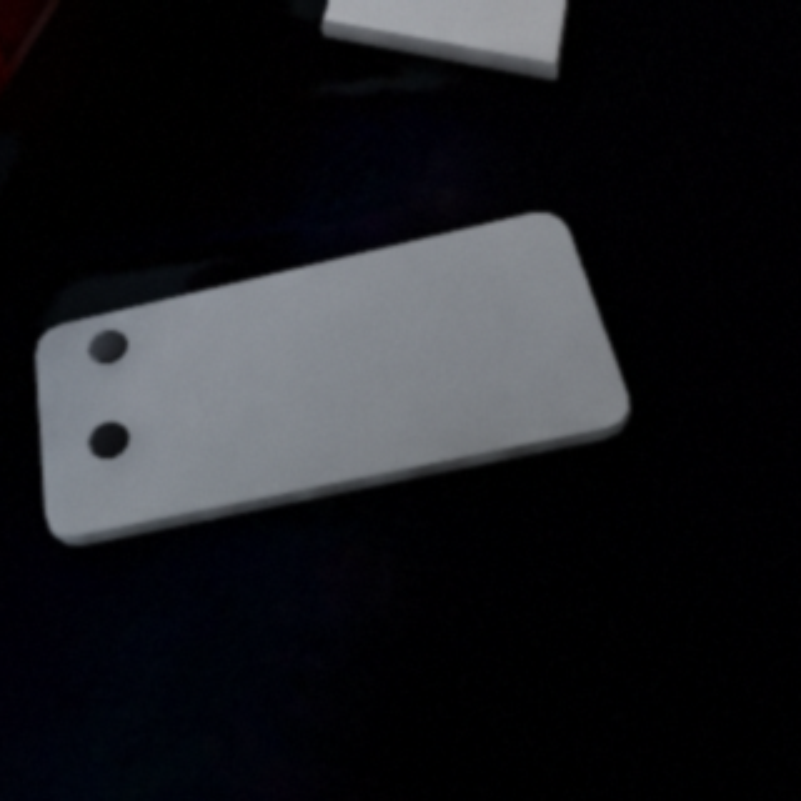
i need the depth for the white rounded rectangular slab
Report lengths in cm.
32.1 centimeters
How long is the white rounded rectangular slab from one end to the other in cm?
16.3 centimeters
